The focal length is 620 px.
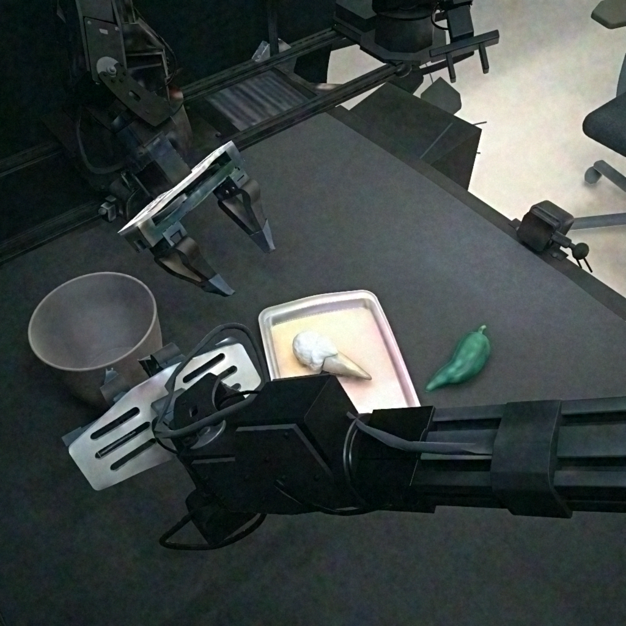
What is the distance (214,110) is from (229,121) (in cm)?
4.2

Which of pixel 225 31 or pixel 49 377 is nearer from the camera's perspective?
pixel 49 377

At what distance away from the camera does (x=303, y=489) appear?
1.030 ft

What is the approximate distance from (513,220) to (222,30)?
0.623 meters

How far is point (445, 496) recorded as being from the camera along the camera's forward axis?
275mm

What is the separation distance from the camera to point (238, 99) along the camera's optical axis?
1.054 metres

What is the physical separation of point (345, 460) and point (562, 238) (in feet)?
1.951

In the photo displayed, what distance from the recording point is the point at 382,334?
73.3 centimetres

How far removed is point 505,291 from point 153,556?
1.655 feet

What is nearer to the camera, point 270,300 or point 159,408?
point 159,408

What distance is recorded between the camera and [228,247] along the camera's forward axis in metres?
0.831

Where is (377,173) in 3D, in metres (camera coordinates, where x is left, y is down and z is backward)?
(-0.096, -0.207, -0.925)

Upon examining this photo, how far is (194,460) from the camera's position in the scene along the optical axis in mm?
352

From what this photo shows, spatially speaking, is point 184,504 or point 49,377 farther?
point 49,377

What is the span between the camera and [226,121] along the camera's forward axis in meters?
1.015

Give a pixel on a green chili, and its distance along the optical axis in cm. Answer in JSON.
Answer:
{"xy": [463, 365], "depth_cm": 68.3}

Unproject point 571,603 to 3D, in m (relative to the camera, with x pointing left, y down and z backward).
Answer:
(-0.228, 0.256, -0.548)

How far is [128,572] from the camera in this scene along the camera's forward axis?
569 mm
